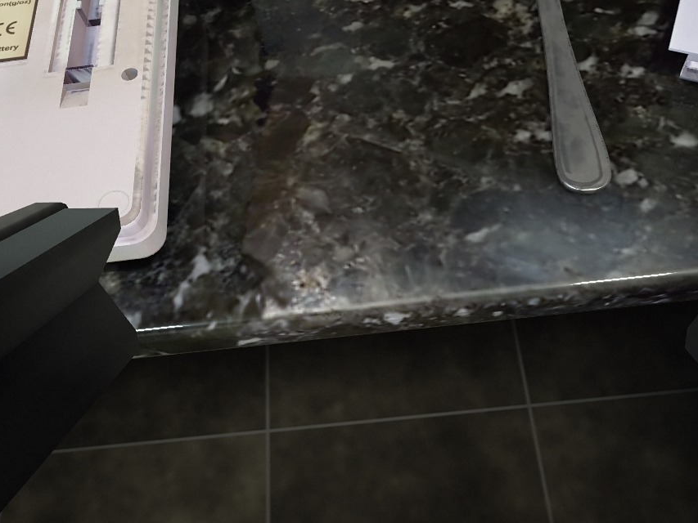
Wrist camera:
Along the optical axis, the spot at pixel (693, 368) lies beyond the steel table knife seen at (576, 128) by 75.0cm.
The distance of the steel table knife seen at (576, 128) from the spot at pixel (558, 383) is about 83.1cm.
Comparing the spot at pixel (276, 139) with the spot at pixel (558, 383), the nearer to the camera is the spot at pixel (276, 139).
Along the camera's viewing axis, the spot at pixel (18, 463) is 7.1cm out.
